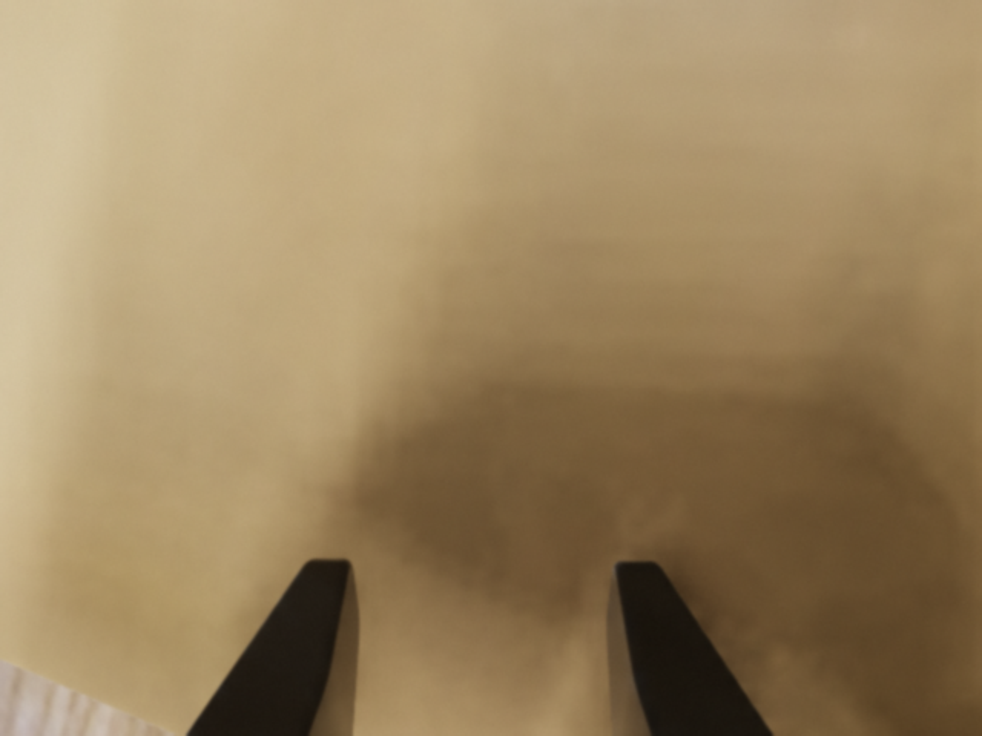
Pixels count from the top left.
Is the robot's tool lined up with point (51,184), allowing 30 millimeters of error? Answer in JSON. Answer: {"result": false}
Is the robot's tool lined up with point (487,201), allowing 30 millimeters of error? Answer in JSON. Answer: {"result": true}
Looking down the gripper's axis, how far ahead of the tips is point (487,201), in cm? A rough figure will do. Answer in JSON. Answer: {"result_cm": 4}
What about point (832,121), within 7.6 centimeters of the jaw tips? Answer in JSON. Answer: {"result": true}
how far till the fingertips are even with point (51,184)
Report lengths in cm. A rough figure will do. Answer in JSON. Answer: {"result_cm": 6}
